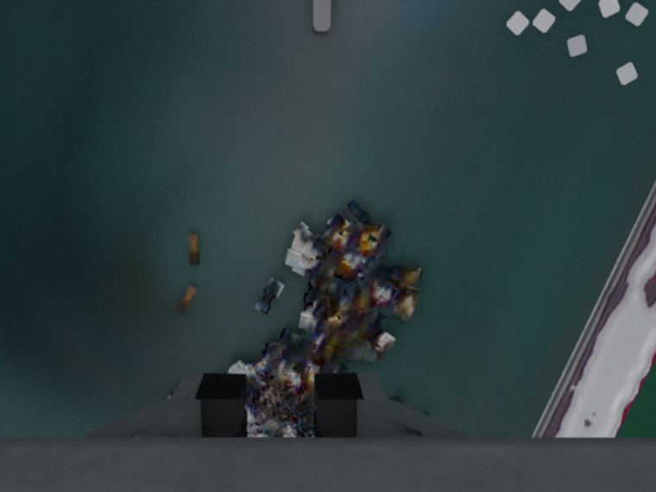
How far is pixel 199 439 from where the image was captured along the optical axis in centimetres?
8.5

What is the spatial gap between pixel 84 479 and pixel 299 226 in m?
0.254

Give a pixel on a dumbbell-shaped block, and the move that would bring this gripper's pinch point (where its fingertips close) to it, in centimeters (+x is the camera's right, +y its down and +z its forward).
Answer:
(263,306), offset (-2.6, -0.2, 19.5)

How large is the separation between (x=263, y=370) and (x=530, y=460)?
271 millimetres

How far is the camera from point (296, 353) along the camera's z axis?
1.111 ft

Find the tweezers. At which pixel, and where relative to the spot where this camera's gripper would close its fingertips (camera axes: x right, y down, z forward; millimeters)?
[319, 10], offset (7, -158, 162)

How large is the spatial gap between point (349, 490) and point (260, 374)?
0.907ft

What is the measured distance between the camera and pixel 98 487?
72 millimetres

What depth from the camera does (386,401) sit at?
0.119 metres

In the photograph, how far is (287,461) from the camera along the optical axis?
7.9 centimetres

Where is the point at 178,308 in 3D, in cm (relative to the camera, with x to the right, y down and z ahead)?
(-8.5, 3.6, 32.9)

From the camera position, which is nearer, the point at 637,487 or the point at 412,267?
the point at 637,487

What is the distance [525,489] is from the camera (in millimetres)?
74

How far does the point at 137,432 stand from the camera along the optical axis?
4.02 inches

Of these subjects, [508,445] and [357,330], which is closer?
[508,445]

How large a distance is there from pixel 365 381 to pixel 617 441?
0.054 m

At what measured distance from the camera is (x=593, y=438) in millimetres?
90

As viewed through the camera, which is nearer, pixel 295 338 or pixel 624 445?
pixel 624 445

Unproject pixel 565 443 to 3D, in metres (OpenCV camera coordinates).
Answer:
(0.034, 0.028, 0.086)
